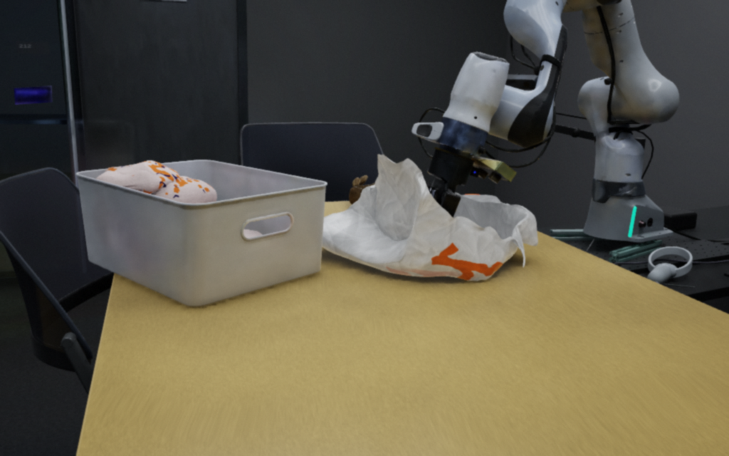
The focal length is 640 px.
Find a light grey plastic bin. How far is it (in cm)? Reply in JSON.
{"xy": [202, 263], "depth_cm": 95.1}
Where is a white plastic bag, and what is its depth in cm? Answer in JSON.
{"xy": [383, 228], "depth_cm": 121.5}
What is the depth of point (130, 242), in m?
1.05
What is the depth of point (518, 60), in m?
1.33
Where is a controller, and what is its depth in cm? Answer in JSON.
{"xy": [665, 271], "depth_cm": 137.6}
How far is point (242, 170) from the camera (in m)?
1.28
